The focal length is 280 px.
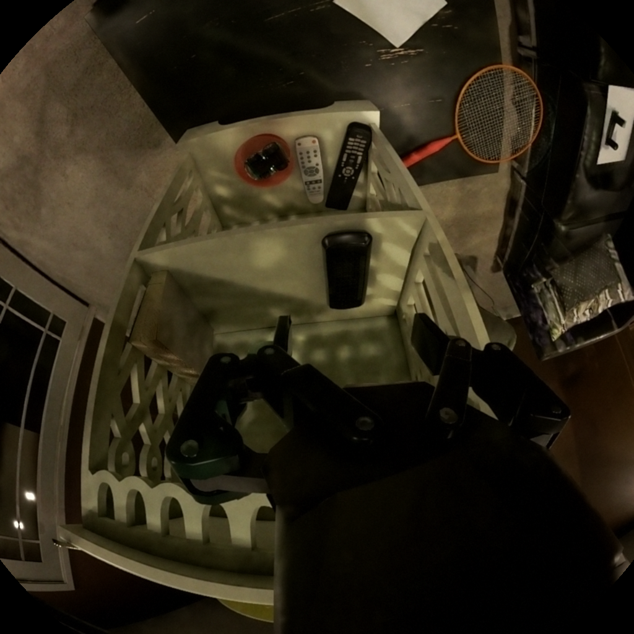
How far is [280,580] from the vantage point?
0.121ft

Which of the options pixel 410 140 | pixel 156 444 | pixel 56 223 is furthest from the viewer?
pixel 56 223

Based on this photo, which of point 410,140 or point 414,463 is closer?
point 414,463

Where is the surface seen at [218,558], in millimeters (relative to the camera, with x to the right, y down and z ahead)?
(-73, 179, 138)

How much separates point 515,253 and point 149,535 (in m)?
1.728

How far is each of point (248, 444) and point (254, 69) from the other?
701 millimetres

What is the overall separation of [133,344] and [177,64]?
0.554 metres

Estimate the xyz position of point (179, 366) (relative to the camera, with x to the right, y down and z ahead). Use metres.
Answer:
(-0.194, 0.070, 0.352)

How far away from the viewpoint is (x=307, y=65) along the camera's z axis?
391mm

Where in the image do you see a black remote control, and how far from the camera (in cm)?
[340,199], 58.4 cm

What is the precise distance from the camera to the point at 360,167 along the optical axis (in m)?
0.512

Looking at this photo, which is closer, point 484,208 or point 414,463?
point 414,463

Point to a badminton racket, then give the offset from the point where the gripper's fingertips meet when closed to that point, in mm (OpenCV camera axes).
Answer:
(414, 156), offset (219, -399, 397)

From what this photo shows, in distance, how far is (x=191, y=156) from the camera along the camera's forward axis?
0.469 m

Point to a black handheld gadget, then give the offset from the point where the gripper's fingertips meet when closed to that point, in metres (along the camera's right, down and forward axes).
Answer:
(352,262), offset (0.021, -0.069, 0.154)

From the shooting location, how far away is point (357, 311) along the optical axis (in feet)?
1.523

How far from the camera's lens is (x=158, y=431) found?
308 millimetres

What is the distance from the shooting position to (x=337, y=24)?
31.0 centimetres

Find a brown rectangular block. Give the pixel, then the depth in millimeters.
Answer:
[165, 304], 313 millimeters

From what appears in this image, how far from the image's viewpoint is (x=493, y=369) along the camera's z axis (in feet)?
0.370

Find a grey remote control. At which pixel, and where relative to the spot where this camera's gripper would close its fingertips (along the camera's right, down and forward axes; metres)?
[311,183], offset (-0.034, -0.291, 0.375)

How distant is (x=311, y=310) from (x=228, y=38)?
0.568 m
